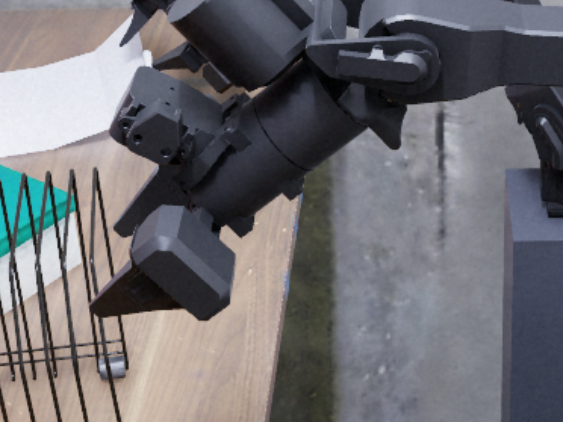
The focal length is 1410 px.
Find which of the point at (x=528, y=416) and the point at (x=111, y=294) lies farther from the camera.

The point at (x=528, y=416).

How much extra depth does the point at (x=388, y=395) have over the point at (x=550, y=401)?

0.74 m.

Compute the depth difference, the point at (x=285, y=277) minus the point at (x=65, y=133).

-0.26 m.

